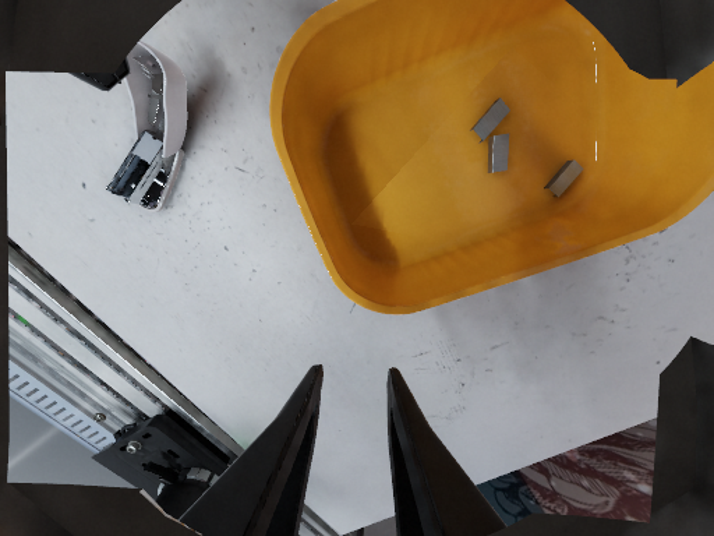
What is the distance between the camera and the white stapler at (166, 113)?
about 135mm
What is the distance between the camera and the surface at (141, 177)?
about 153mm
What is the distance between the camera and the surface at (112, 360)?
about 230mm
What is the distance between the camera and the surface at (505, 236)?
about 180mm
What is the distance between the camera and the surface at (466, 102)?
about 161mm
